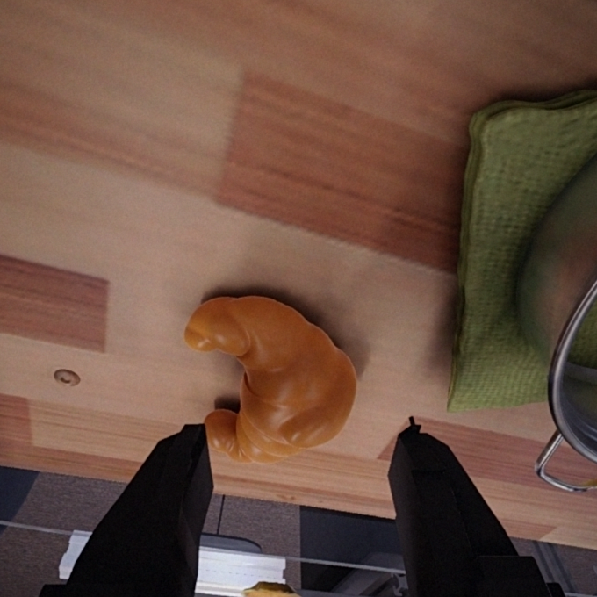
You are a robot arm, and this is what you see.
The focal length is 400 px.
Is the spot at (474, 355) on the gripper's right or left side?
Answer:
right
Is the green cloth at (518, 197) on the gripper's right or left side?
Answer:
right
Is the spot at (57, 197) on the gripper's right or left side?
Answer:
left
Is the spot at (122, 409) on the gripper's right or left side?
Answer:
left
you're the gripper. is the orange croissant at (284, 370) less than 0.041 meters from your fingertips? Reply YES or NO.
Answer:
YES
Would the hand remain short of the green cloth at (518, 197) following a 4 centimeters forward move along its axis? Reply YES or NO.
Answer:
NO
